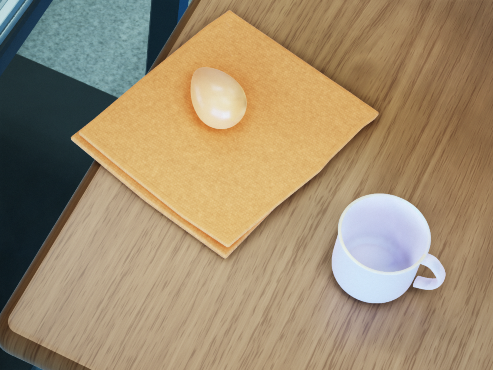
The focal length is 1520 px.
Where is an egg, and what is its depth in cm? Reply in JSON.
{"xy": [212, 99], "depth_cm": 90.0}
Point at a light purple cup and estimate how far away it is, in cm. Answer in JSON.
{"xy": [374, 261], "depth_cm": 89.3}
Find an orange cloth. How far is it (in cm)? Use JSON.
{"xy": [284, 126], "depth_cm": 93.0}
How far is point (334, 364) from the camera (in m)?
0.857
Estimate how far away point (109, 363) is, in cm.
84.2
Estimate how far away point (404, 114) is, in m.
0.954
